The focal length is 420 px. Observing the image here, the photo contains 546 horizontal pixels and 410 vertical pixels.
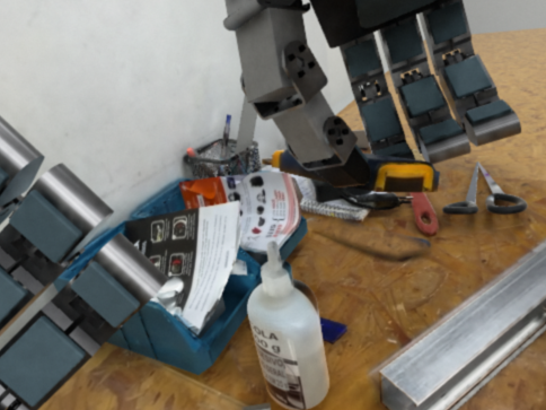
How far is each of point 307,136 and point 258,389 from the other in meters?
0.210

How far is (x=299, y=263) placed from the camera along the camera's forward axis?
18.62 inches

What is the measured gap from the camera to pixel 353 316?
0.390m

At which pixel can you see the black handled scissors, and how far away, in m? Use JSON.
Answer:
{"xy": [518, 208], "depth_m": 0.455}

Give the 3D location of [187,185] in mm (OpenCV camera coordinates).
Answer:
(-107, -24, 518)

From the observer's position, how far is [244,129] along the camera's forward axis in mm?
567

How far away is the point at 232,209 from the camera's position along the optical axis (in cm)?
39.2

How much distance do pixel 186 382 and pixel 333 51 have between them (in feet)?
2.574

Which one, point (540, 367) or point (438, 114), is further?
point (540, 367)

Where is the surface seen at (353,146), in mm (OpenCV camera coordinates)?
(47, -35, 248)

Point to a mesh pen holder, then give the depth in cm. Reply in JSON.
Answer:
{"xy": [199, 174], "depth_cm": 55.1}

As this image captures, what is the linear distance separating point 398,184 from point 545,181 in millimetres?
397

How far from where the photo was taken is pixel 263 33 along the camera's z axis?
221mm

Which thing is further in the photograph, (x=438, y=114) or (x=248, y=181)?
(x=248, y=181)

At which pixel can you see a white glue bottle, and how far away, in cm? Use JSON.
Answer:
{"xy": [298, 342], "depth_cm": 28.0}

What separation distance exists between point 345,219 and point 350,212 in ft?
0.036

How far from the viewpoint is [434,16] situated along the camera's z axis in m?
0.303

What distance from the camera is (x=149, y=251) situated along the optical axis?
16.57 inches

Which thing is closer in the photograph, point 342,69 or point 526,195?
point 526,195

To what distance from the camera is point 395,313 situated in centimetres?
38.7

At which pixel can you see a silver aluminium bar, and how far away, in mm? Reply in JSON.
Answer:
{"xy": [493, 322], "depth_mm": 320}
